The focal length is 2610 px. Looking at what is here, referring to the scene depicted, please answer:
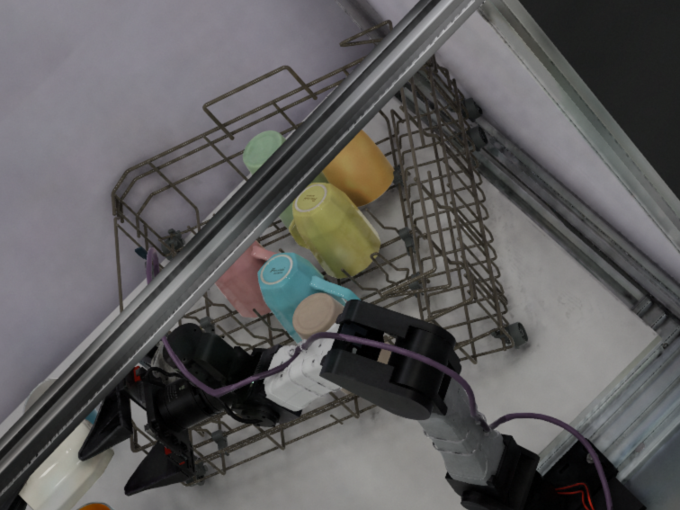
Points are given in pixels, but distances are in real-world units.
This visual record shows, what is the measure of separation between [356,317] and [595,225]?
2.043 ft

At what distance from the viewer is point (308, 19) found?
3580 millimetres

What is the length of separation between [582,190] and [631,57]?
119.3 centimetres

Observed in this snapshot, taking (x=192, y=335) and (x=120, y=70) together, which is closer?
(x=192, y=335)

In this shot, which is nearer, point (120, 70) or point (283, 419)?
point (283, 419)

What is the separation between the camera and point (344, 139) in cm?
223.7

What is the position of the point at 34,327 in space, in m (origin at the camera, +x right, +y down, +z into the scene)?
(-0.422, 0.101, 3.610)

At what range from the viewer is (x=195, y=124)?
3571 millimetres

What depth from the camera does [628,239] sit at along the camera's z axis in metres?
3.316

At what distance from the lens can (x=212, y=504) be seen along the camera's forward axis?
3.384 metres

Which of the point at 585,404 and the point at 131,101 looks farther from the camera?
the point at 131,101

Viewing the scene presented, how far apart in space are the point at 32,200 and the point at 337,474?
1.869 ft

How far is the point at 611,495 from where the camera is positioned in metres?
3.069

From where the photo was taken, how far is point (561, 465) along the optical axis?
3.120 meters

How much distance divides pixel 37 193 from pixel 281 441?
0.490 metres

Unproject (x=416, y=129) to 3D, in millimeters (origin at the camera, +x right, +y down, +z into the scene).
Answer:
(103, -169, 3531)

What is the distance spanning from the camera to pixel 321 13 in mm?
3586
